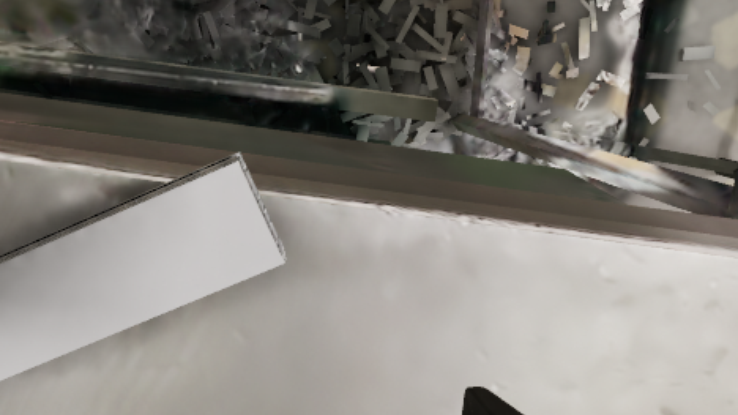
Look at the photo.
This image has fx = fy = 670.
<question>Of the two, the spot at x=164, y=210 and the spot at x=530, y=60, which is closest to the camera?</question>
<answer>the spot at x=164, y=210</answer>
<question>Please tell me whether the spot at x=188, y=38 or the spot at x=52, y=267 is farther from the camera.</question>
<answer>the spot at x=188, y=38</answer>
<question>What depth does the camera see the spot at x=139, y=261 at? Answer in m.</question>
<answer>0.205 m</answer>
